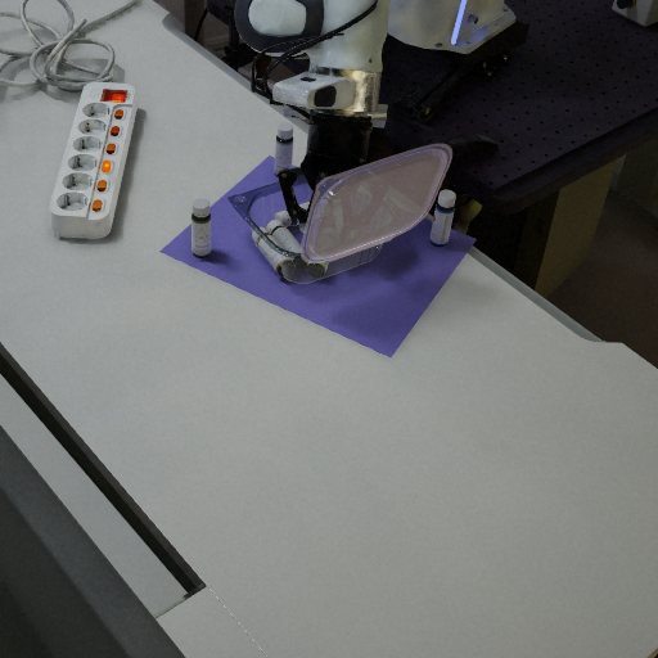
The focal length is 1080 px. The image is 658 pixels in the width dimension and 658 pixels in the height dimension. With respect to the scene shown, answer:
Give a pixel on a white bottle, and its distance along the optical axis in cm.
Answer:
[280,144], 145.8 cm

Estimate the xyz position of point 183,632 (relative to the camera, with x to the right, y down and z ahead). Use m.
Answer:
(-0.133, 0.277, 0.988)

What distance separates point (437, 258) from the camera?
4.592 feet

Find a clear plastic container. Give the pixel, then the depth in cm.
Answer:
[395,204], 125.1 cm

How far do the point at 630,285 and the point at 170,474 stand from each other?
1.666 metres

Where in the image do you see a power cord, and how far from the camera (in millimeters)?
[71, 88], 1582 millimeters

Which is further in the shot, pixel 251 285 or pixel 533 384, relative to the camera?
pixel 251 285

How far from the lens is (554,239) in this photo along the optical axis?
2.291 metres

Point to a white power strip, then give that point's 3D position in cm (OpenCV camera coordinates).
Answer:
(107, 111), at (-31.4, -30.8, 153.5)

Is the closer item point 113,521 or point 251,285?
point 113,521

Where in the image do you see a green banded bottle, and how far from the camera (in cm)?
[198, 249], 135.2 cm

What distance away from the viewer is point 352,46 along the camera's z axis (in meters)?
1.252

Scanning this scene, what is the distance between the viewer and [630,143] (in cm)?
163.1

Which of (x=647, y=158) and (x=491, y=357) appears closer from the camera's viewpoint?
(x=491, y=357)

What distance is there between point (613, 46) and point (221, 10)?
65.4cm

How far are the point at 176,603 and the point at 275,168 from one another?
681 millimetres

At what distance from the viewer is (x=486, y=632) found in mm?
1012

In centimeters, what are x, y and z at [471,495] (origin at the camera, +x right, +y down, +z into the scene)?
(14.8, 17.3, 112.7)

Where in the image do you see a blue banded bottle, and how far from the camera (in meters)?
[440,222], 1.388 meters

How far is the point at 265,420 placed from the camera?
1.180 m

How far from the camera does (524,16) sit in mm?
1851

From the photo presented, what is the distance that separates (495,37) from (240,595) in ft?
3.324

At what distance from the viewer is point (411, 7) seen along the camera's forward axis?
1.602 metres
